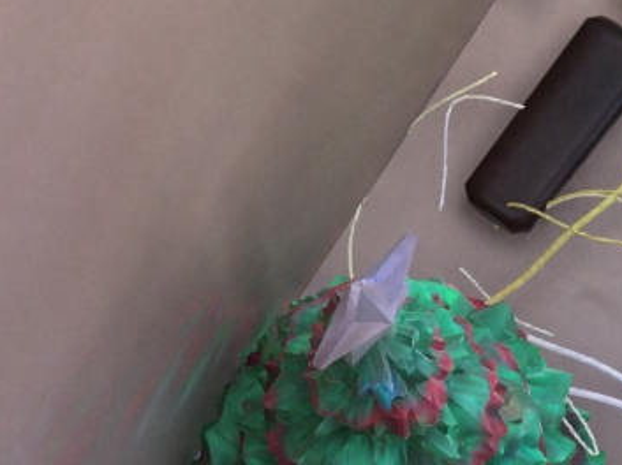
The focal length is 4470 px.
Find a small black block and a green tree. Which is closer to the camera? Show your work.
Small black block: pixel (552, 131), depth ~ 113.2 cm
Green tree: pixel (444, 358), depth ~ 98.4 cm
Depths: 98.4 < 113.2
Closer to the camera: green tree
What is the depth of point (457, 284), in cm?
113.0
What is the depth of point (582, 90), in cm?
113.6
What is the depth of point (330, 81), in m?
1.04
